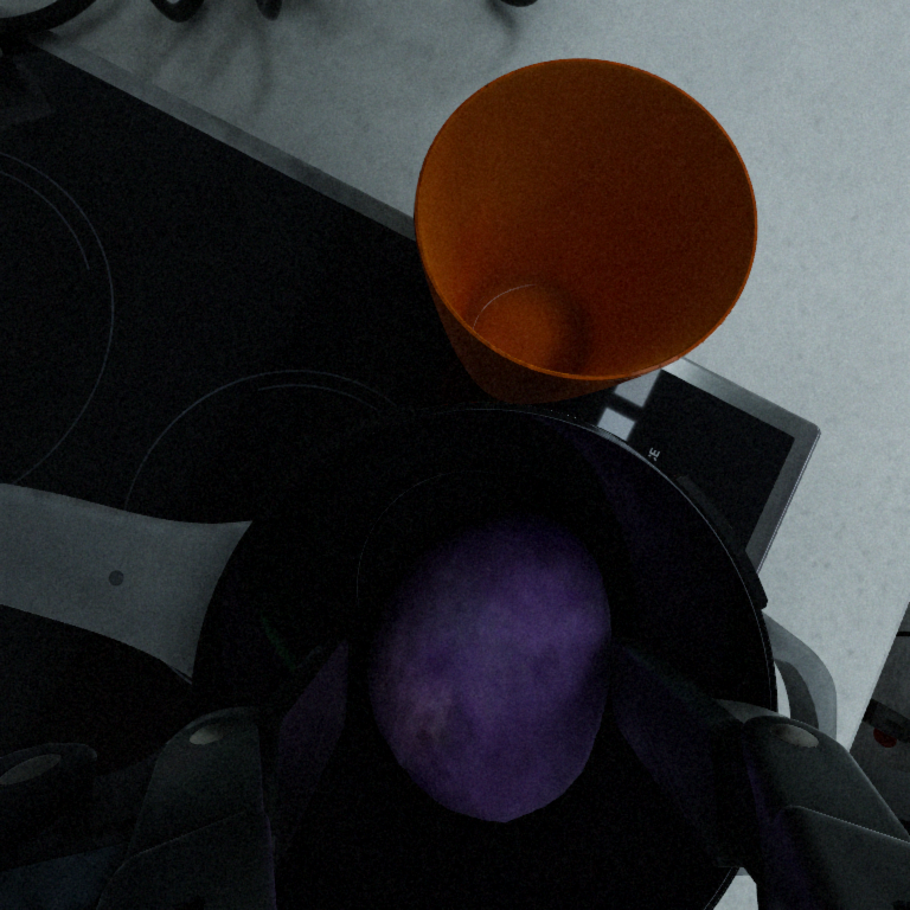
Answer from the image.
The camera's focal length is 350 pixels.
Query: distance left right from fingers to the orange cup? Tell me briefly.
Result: Estimate: 38 mm right.
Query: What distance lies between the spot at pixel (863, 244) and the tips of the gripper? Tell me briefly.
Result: roughly 258 mm
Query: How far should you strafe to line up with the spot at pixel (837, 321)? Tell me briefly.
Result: Estimate: 173 mm right.
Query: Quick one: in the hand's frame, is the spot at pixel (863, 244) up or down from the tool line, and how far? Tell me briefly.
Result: It's 168 mm up in the gripper's frame.
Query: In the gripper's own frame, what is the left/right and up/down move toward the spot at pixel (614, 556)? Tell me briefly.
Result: 49 mm right and 27 mm up in the gripper frame.
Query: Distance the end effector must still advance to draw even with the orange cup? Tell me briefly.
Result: About 6 mm.
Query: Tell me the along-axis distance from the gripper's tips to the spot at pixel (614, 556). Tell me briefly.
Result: 20 mm from the fingertips.
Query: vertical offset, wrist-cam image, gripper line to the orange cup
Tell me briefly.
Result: Should be 139 mm up.
